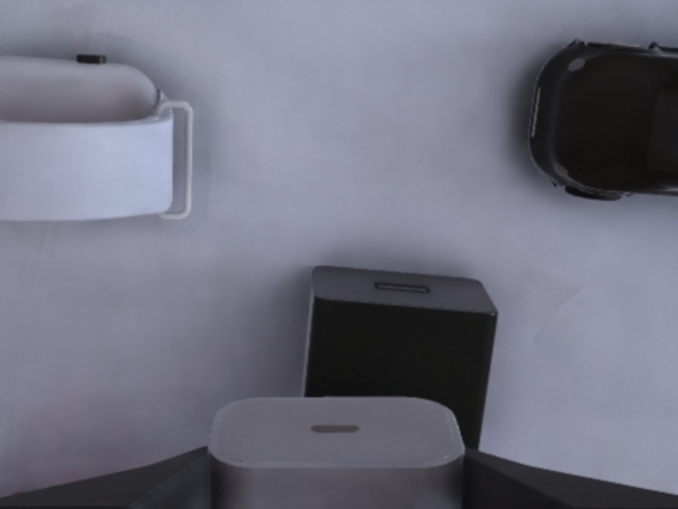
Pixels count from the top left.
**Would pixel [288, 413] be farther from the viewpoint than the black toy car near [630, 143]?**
No.

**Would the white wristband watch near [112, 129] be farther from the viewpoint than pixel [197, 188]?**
No.

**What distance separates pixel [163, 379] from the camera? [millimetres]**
258

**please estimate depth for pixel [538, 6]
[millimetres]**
237

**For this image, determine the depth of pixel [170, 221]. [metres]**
0.247

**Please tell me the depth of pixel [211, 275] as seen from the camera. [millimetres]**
251

